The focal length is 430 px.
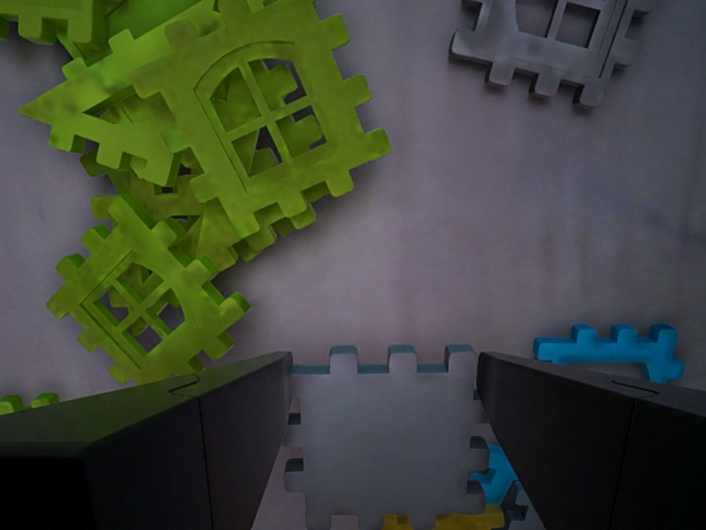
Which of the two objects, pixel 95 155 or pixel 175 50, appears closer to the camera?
pixel 175 50

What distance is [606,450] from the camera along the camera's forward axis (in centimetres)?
6.1

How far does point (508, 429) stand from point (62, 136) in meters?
0.136

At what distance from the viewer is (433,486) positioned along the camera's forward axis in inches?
4.48

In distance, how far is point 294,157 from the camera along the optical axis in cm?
11.5

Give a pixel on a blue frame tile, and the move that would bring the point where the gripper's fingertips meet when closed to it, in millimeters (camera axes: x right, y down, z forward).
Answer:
(658, 355), offset (100, 7, 44)

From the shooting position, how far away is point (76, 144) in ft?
0.397

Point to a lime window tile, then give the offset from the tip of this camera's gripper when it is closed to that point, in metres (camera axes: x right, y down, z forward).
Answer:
(105, 333), offset (-0.089, -0.004, 0.025)

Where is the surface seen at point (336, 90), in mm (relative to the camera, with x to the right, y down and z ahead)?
(-4, -44, 109)

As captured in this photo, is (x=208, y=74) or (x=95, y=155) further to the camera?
(x=95, y=155)

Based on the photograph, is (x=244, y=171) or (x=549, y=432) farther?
(x=244, y=171)

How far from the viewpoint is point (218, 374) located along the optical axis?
0.074m

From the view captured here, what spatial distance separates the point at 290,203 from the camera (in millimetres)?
118

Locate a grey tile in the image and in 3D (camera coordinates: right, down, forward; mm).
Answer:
(612,47), at (76, -64, 126)

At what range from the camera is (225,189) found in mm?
116

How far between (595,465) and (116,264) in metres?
0.128

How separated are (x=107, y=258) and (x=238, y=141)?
0.176 feet

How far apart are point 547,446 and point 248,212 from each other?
8.9 centimetres

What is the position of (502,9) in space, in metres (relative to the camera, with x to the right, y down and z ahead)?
(0.043, -0.074, 0.124)

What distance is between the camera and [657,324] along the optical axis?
6.13 inches
